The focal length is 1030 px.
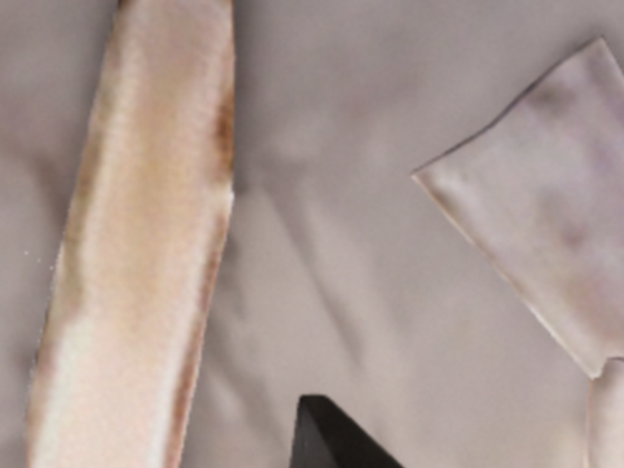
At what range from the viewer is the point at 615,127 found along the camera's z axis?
6.37 inches

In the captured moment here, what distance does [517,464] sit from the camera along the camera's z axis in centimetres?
16.7

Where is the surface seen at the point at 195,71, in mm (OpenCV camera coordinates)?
(-17, -23, 145)

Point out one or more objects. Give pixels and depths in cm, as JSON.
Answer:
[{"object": "tan kindling", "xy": [169, 13], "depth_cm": 14.4}]

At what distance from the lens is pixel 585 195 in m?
0.162

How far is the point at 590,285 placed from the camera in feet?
0.538

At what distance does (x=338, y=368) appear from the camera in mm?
160

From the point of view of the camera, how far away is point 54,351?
148mm

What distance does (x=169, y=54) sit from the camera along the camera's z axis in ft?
0.474

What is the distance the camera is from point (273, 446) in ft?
0.524
